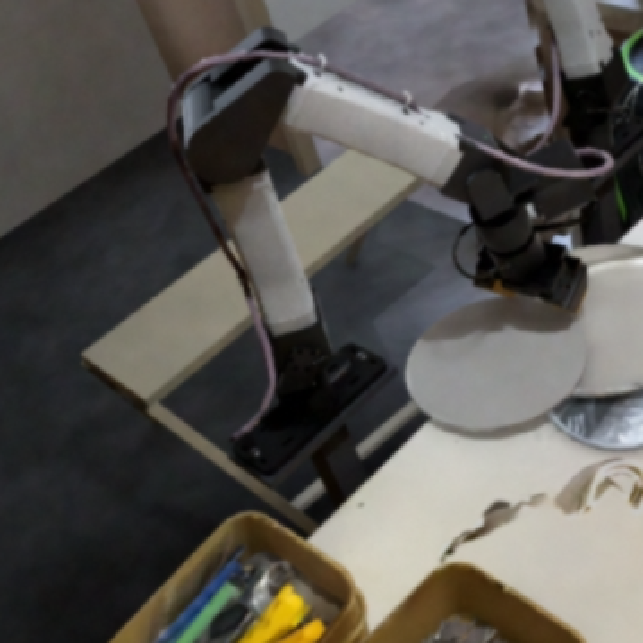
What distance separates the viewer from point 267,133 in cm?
87.1

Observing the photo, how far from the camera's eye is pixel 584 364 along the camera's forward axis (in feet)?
3.438

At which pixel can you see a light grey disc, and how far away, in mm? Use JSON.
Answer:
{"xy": [498, 337], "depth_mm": 1120}

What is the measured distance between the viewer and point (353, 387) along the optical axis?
3.759 ft

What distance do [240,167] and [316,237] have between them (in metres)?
1.096

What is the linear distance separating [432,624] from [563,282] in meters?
0.411

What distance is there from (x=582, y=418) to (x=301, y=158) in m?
2.151

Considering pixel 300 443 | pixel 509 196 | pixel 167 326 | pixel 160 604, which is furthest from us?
pixel 167 326

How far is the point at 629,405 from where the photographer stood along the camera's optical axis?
1.018m

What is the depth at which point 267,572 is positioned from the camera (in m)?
0.889

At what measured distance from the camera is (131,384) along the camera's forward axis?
181.2 centimetres

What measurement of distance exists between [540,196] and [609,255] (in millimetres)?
258

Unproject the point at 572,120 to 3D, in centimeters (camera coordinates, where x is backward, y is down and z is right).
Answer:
(-128.5, -27.1, 33.7)

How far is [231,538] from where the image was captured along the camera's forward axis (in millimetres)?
900

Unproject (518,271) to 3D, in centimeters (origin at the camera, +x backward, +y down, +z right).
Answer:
(-105.0, -5.5, 21.6)

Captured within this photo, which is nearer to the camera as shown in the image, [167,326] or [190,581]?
[190,581]

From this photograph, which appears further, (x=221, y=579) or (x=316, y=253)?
(x=316, y=253)

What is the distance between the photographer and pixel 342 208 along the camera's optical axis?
2030mm
